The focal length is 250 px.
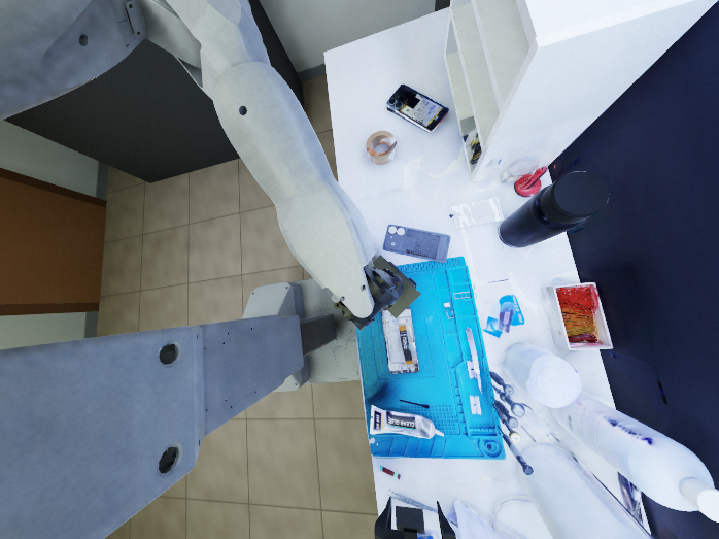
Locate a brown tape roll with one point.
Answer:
(373,142)

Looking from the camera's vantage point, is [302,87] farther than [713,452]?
Yes

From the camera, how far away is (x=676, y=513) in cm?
45.2

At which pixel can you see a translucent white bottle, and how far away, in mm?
(646, 447), 362 mm

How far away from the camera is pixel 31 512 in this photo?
0.611ft

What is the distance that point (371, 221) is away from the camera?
0.688m

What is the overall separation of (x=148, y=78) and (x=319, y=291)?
1.273 meters

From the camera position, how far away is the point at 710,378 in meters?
0.357

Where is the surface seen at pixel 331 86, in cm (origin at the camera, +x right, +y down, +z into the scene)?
(-9.8, -59.7, 76.1)

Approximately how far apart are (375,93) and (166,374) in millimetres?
845

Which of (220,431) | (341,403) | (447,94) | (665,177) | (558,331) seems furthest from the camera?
(220,431)

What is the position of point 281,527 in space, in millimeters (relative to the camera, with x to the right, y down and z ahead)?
(-436, 1393, 1386)

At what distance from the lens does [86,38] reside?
0.234 meters

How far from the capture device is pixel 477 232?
629mm

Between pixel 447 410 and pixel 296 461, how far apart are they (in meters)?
1.227

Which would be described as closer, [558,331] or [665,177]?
[665,177]

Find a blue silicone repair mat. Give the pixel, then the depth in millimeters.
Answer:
(450, 365), 606 millimeters

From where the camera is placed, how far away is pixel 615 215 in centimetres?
45.0

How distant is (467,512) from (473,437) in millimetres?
150

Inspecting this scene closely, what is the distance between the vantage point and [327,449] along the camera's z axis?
54.28 inches
